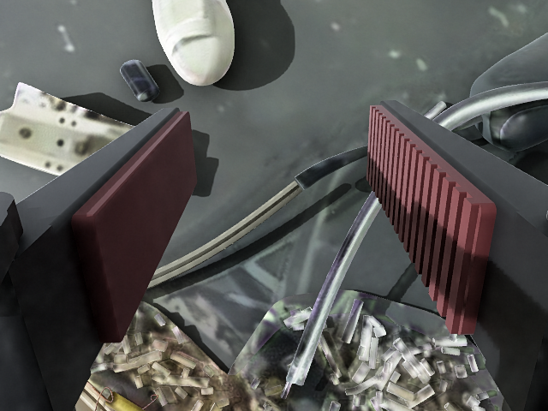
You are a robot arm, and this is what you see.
> Estimate the sideways and vertical offset of the cream inline switch at 193,36 from the gripper's line of sight. [cm] Roughly is fine. Answer in a sentence.
The gripper is lined up with the cream inline switch at 193,36 once it moves 4cm left and 3cm up.
> Tool tip moves 20cm along its heading. Still short of the cream inline switch at 193,36 afterwards? Yes or no?
no
> Which way should the end effector shift to line up with pixel 38,137, left or right? Answer in a sentence.
With respect to the fingers, pixel 38,137 is located on the left.
> On which side, left or right, of the fingers is pixel 166,316? Answer in a sentence.
To grasp pixel 166,316, the jaws have to slide left.
> i need the depth for pixel 38,137
[cm] Roughly is fine. Answer in a sentence.
The depth of pixel 38,137 is 21cm.
> Is the target, pixel 429,327, left or right of where the fingers are? Answer in a sentence.
With the gripper as reference, pixel 429,327 sits to the right.
> Going by the picture from the wrist, should the gripper shift up or shift down to point at pixel 429,327? Answer in a sentence.
In the wrist camera image, pointing straight at pixel 429,327 requires the gripper to move down.
